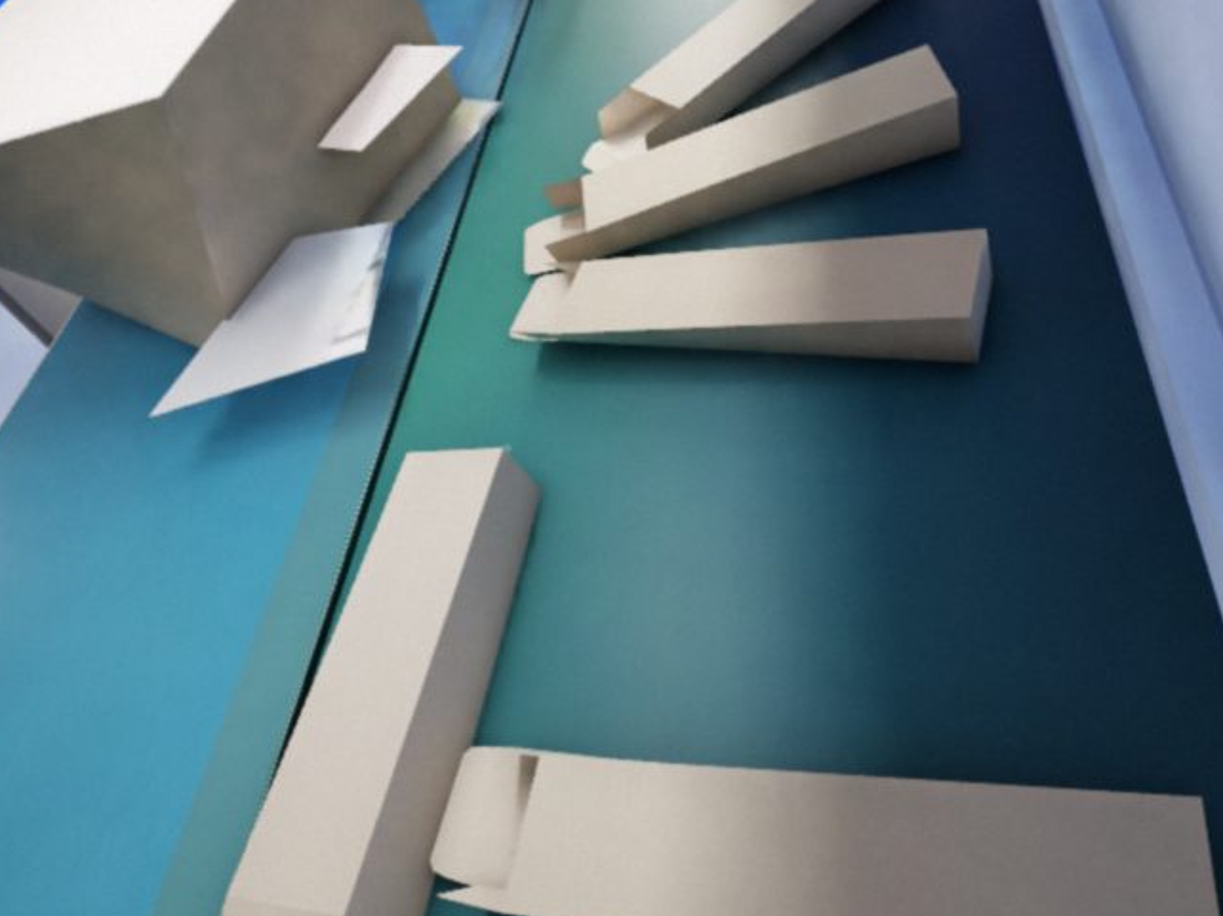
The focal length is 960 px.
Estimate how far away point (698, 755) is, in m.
0.455
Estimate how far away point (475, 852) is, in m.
0.460
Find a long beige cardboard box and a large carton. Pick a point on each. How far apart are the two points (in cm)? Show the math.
Long beige cardboard box: at (435, 572), depth ≈ 52.2 cm
Large carton: at (147, 202), depth ≈ 65.9 cm
Offset across the image ≈ 32.2 cm
Depth offset = 65.9 - 52.2 = 13.7 cm
Straight-line distance = sqrt(offset across the image^2 + depth offset^2) = sqrt(32.2^2 + 13.7^2) = 35.0 cm
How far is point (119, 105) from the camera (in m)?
0.590
